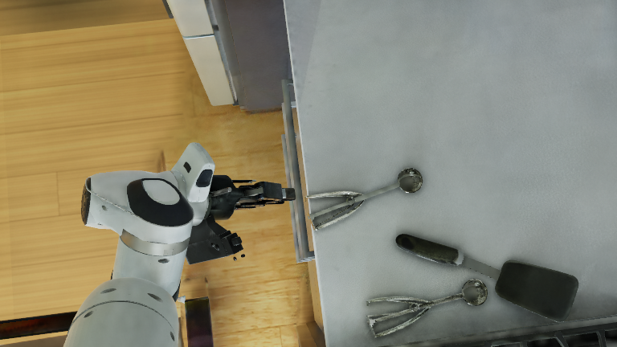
Find the distance between the counter drawer near [302, 224] and the camera.
A: 53 cm
B: 111 cm
C: 478 cm
D: 230 cm
B

47 cm — is the spatula near [541, 298] closer than that to the camera?
A: Yes
B: No
B

the depth at the metal scoop near [471, 293]?
A: 103 cm
B: 57 cm
A

The spot at pixel [230, 2] — depth?
A: 120 cm
B: 794 cm
C: 225 cm
D: 423 cm
A

The spot at pixel [44, 160] is less than 100 cm from camera, true?
A: Yes
B: No
B

How far away from the viewer does the spot at pixel [342, 124] sit?
A: 69 cm
B: 107 cm
B

What's the spatial distance between the spatula near [541, 298] and the spot at pixel [44, 160]?
A: 77 cm
B: 155 cm
B

Checking: how far is the spot at pixel [24, 43] from my camera right now?
A: 200 cm
B: 398 cm
A

